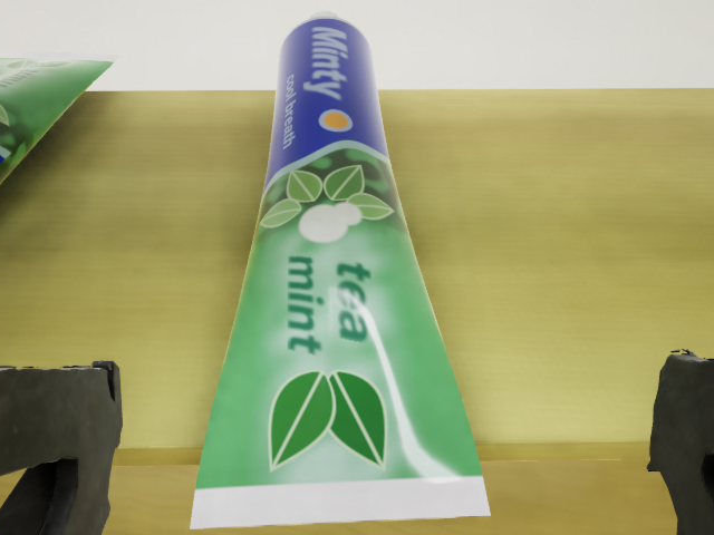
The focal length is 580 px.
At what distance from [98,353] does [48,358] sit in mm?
11

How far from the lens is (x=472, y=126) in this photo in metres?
0.21

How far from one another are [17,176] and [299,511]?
143mm

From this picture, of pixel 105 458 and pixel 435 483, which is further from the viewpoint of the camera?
pixel 435 483

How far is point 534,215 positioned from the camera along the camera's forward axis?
0.559 feet

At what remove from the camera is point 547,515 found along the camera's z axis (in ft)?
0.94

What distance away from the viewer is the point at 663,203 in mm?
177

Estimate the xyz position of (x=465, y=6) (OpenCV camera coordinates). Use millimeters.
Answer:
(50, -121, 271)

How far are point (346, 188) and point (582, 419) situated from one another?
0.231 ft

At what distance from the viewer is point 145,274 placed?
0.15 metres

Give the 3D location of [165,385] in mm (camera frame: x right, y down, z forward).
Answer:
(-41, 25, 124)

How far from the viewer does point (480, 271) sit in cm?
15.3

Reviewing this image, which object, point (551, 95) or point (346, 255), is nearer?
point (346, 255)

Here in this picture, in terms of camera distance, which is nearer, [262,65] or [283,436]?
[283,436]

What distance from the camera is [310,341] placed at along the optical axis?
0.11 m

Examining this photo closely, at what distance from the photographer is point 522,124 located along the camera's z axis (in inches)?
8.20

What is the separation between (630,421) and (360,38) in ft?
0.45
